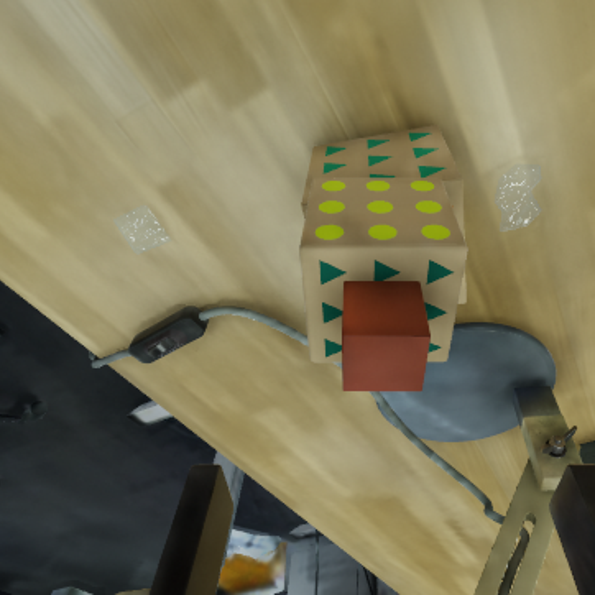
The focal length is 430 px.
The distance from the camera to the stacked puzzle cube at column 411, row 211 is 15 cm.
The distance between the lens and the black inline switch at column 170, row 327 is 30 cm.
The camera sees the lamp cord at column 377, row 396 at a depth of 33 cm.
